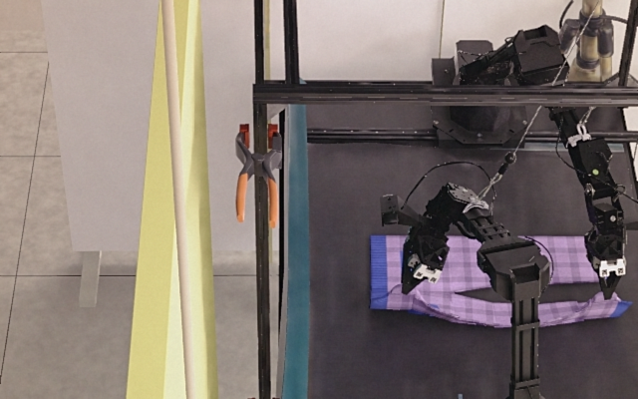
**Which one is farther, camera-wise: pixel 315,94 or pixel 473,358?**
pixel 473,358

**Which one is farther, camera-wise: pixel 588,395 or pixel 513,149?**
pixel 513,149

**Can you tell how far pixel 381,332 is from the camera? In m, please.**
3.33

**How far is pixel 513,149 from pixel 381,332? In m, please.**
0.61

